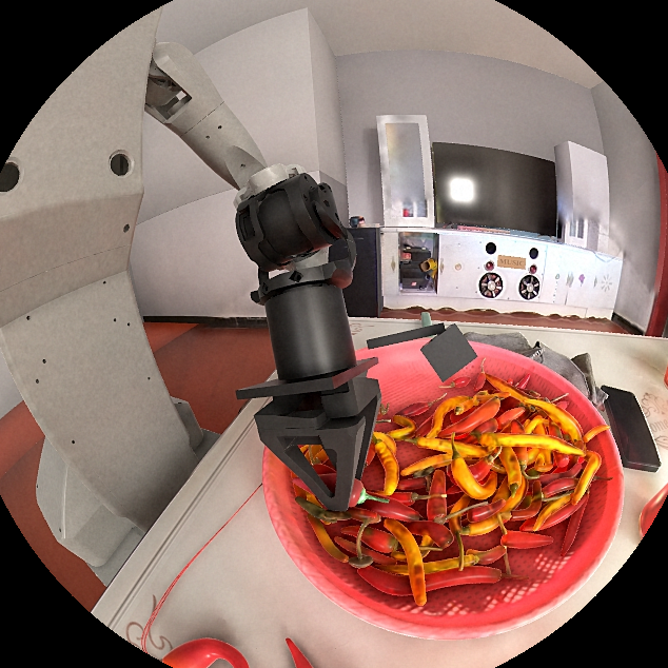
- the orange chili at (408, 543) camera range: 12.8 centimetres.
- straight-line distance the red chili at (432, 577) to the orange chili at (408, 543): 3.3 centimetres.
- range to the red chili at (432, 577): 10.1 centimetres.
- the surface at (523, 454) ↔ the surface at (300, 453) distance: 19.3 centimetres.
- the surface at (523, 454) z distance from camera: 16.6 centimetres.
- true distance the surface at (144, 498) to the surface at (608, 414): 65.2 centimetres.
